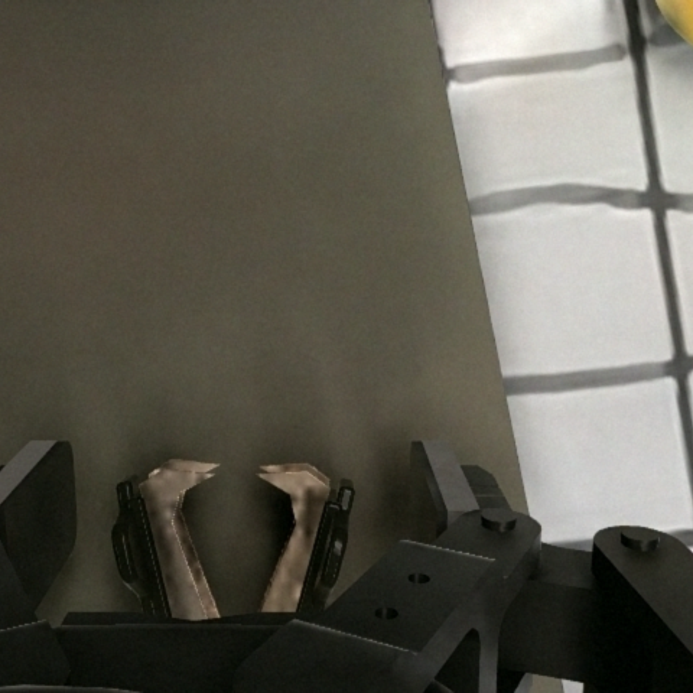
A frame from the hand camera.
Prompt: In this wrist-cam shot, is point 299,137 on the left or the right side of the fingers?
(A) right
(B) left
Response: (A) right

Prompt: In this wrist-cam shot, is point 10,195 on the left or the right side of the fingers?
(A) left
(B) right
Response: (A) left

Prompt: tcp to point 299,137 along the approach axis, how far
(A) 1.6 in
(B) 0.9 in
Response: (A) 1.6 in

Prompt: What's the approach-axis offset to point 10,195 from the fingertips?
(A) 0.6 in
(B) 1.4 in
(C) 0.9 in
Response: (B) 1.4 in

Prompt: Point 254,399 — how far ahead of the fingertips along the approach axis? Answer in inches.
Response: 0.8 in

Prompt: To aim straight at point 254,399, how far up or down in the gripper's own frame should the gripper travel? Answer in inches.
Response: 0.5 in up

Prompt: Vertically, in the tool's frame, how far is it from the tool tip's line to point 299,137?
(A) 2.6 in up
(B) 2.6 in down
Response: (A) 2.6 in up

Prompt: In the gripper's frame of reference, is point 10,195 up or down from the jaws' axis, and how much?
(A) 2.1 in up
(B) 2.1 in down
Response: (A) 2.1 in up

